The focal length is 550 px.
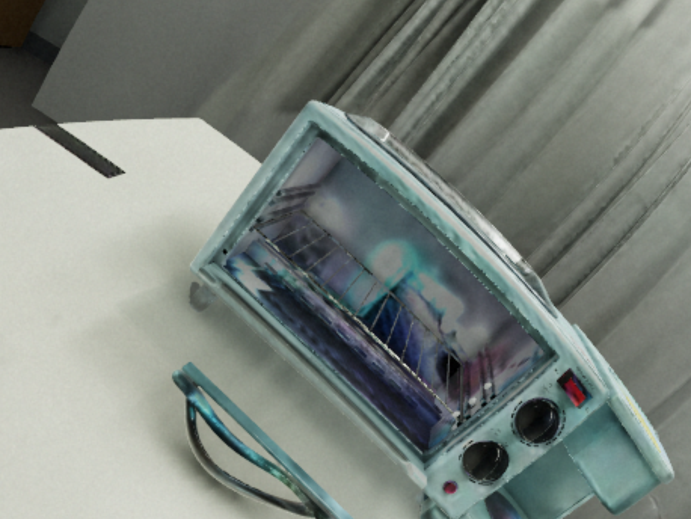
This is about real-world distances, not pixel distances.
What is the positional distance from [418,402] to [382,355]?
55 millimetres

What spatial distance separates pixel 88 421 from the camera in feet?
0.902

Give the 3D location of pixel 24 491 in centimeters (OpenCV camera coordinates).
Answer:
(-14.9, 10.7, 20.9)

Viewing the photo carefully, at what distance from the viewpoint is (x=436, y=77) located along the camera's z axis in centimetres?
184.3

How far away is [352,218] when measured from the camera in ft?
1.918

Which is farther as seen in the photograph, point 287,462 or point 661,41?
point 661,41

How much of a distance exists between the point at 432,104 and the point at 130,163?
57.28 inches

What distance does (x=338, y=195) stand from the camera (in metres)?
0.583

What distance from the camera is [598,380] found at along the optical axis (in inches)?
15.58

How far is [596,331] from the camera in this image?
1.345m

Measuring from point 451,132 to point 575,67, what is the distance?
0.490 metres

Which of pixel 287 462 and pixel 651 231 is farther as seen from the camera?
pixel 651 231

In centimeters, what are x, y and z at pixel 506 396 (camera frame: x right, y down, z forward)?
(13.2, 10.1, 42.2)

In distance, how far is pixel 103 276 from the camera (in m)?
0.400

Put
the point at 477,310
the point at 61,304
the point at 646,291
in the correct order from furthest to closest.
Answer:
the point at 646,291, the point at 477,310, the point at 61,304

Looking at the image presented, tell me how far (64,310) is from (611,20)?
73.46 inches

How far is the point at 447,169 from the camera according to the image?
1.823 metres
